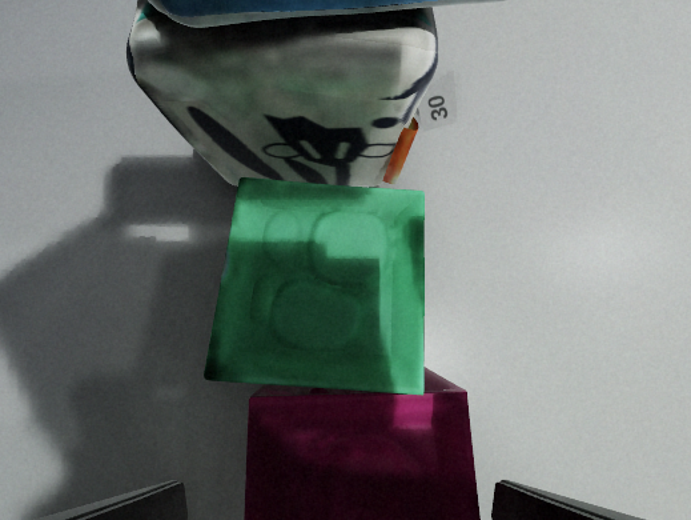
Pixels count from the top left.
Q1. Tell me the distance from the camera to the green block @ [293, 295]. Tell me briefly.
A1. I'd estimate 8.2cm.

Q2. I'm wondering how far the green block @ [293, 295] is from the surface at [495, 103]. Tell me briefly.
A2. Looks like 14.6cm.

Q3. Checking: how far is the surface at [424, 50] from my camera right now? Tell me briefly.
A3. 6.9cm.

